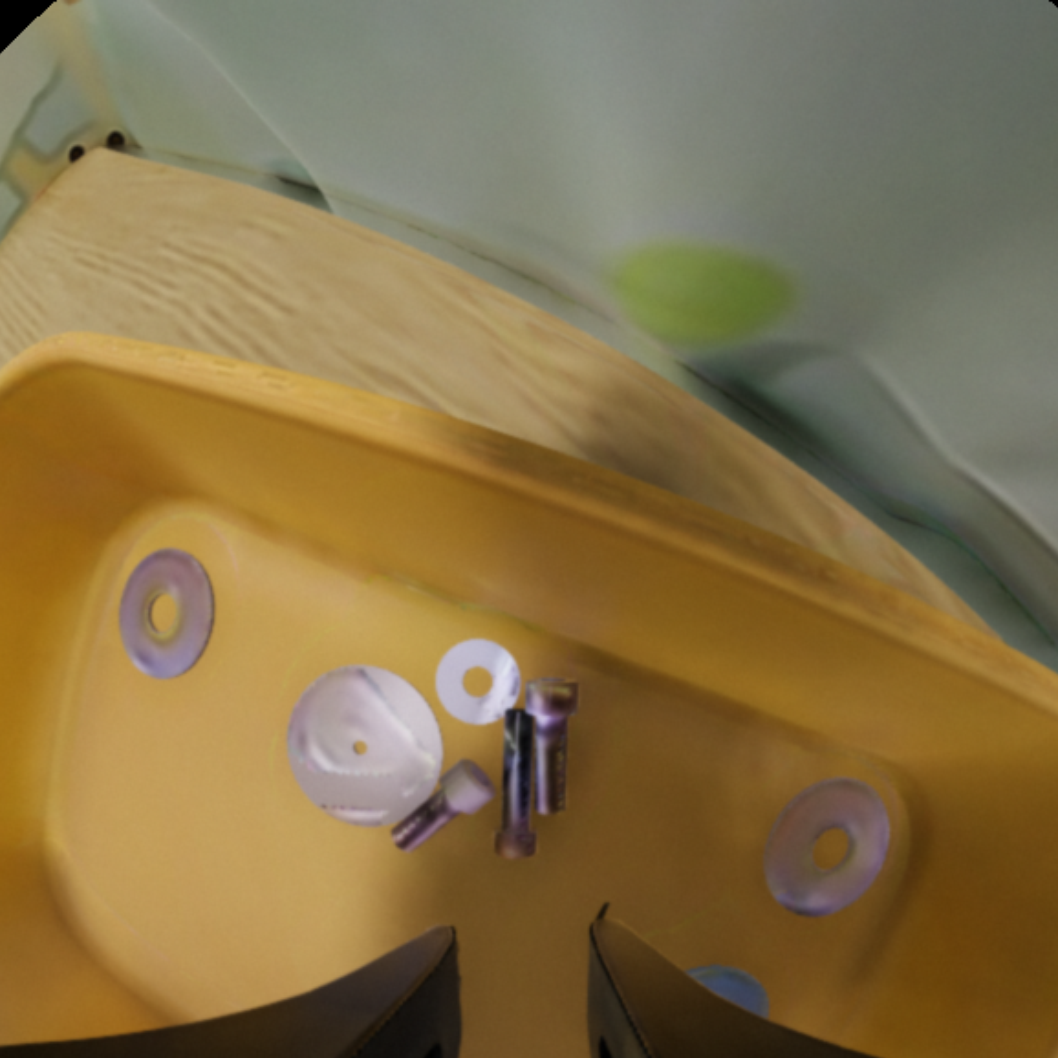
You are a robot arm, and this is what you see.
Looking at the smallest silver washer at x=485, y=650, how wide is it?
Approximately 1.6 cm

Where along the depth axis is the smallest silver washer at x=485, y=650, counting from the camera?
Approximately 10.1 cm

